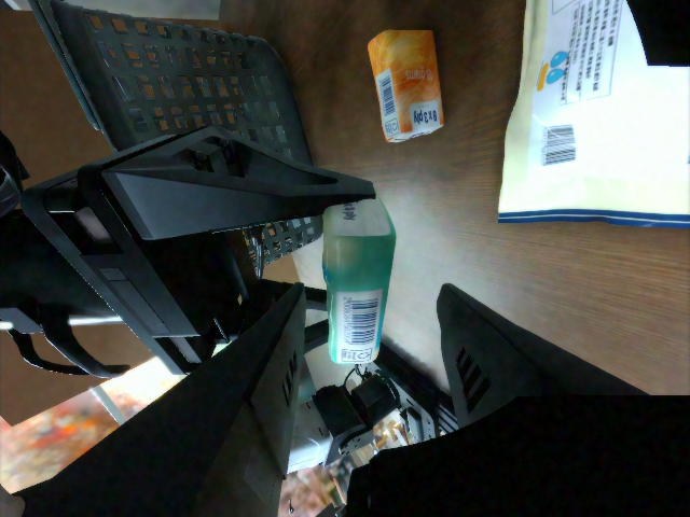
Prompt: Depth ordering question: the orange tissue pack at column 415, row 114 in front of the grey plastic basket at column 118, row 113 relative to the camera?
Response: Yes.

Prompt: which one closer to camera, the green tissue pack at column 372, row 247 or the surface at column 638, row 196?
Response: green tissue pack at column 372, row 247

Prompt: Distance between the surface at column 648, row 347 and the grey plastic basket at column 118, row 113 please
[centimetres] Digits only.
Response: 53.8

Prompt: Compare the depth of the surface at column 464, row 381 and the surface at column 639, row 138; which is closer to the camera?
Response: surface at column 464, row 381

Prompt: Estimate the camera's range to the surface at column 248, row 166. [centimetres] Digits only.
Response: 11.1

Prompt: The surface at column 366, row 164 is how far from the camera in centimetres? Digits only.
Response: 33.0

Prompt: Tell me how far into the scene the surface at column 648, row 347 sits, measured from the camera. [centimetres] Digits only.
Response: 15.5

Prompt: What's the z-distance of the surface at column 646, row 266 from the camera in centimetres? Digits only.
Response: 14.4

